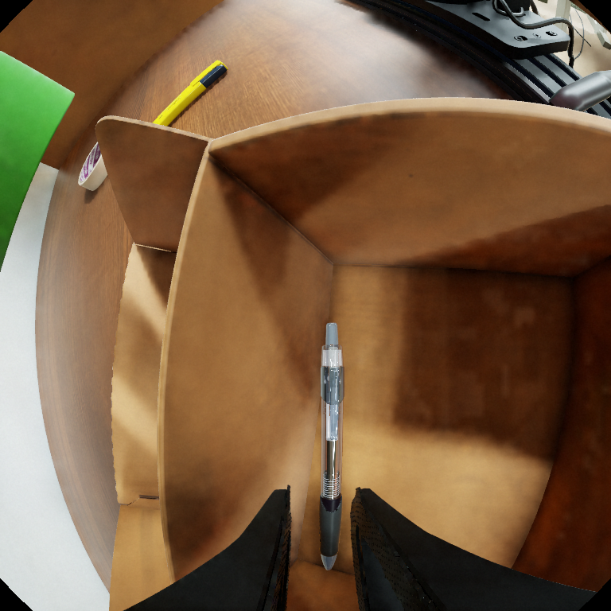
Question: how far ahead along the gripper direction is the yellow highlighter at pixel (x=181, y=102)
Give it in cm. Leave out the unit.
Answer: 18.8

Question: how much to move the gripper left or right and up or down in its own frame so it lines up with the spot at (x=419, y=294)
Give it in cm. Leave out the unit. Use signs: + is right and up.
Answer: (4.9, 6.1)

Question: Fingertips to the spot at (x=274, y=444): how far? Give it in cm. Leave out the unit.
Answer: 3.1

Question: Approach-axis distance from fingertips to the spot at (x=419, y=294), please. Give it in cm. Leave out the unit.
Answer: 6.0

